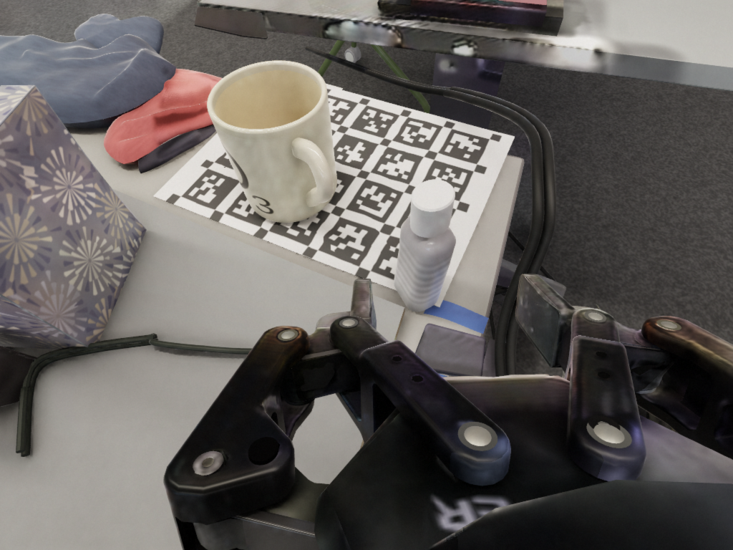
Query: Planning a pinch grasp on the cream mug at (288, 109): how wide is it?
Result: about 81 millimeters
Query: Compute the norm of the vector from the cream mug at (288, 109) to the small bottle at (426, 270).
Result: about 197 millimeters
